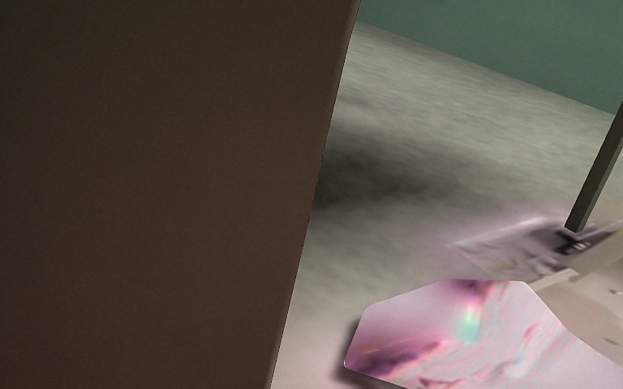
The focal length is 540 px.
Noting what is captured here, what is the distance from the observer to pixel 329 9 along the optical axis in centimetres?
10.7

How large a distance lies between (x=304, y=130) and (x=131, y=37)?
4.5 centimetres

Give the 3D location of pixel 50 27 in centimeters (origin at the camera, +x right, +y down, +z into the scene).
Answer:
(-3.7, -2.3, 7.6)

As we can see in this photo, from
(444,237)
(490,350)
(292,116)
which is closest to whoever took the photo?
(292,116)

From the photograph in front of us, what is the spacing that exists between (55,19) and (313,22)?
0.05 metres

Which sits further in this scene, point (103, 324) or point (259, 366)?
point (259, 366)

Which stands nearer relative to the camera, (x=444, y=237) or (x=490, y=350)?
(x=490, y=350)

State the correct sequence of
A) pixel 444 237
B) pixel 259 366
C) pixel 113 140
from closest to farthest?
pixel 113 140 → pixel 259 366 → pixel 444 237

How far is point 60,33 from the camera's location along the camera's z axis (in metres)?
0.08

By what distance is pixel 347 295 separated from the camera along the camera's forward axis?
882mm

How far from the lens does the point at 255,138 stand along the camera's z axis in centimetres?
11.0

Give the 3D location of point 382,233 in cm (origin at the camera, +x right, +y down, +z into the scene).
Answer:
(14.5, 8.0, 110.5)

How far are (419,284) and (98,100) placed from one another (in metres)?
0.92

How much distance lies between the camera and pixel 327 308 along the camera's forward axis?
0.84m

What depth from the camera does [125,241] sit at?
0.336 feet

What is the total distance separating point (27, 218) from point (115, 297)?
0.088 feet

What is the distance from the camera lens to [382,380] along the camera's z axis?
28.41 inches

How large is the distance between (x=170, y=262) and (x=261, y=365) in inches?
2.12

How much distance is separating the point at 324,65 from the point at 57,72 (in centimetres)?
5.3

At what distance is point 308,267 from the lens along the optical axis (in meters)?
0.93

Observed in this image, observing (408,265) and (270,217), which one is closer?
(270,217)

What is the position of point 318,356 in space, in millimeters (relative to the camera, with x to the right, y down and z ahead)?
(9, 221, 738)

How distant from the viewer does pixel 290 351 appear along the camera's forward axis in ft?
2.41
